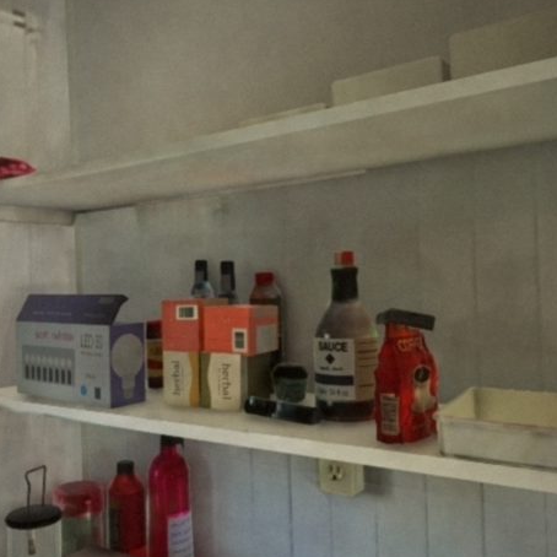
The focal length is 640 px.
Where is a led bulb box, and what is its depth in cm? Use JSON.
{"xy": [109, 368], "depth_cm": 100.8}
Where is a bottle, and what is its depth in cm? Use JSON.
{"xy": [344, 371], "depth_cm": 84.7}
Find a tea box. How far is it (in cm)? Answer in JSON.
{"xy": [180, 383], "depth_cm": 99.8}
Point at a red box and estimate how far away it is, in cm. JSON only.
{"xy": [260, 330], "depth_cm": 97.6}
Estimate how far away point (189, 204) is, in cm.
126.3
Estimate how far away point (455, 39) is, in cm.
76.3
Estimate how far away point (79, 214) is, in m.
1.46
